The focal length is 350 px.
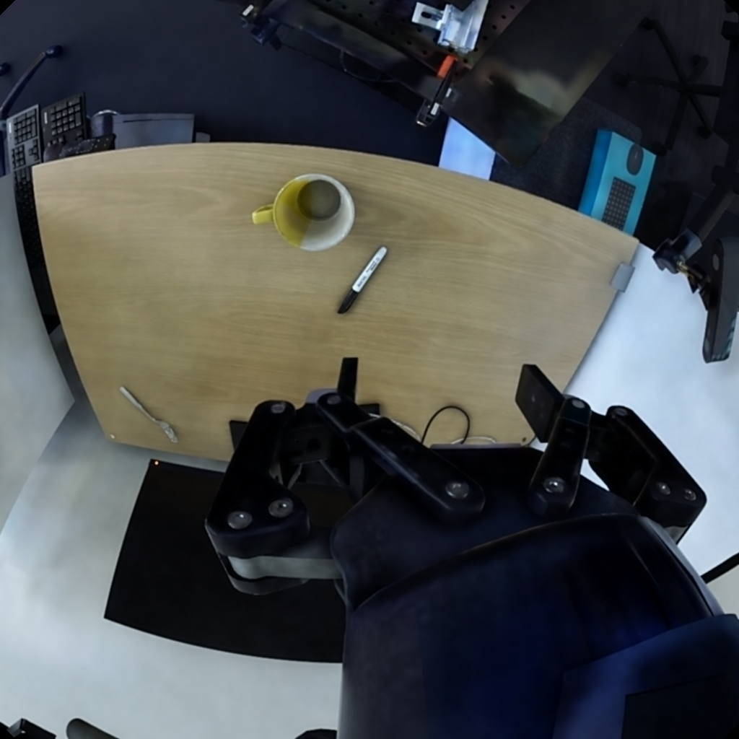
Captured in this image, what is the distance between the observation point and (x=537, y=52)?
325mm

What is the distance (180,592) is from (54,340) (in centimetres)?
141.8

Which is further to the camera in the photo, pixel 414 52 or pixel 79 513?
pixel 79 513

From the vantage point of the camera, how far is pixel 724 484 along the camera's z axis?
0.318 m

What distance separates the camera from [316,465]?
2.819 feet

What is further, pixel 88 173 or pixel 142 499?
pixel 142 499

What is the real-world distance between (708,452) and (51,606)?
1370 mm

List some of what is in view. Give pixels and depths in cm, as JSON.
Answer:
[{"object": "carton", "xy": [610, 191], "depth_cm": 59.2}]

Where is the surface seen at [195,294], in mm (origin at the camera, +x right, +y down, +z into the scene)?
(-310, -133, 566)

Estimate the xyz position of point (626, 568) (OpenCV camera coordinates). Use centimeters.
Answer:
(3.3, 2.6, 3.2)

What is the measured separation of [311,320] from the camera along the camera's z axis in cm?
61.5

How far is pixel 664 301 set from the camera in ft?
1.577

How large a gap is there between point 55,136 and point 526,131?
0.982 meters

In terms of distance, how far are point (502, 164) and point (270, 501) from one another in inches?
30.70

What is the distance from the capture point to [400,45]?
324 mm

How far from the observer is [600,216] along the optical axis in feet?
2.068

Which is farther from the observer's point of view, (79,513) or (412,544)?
(79,513)

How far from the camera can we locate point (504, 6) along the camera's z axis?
27.4 centimetres
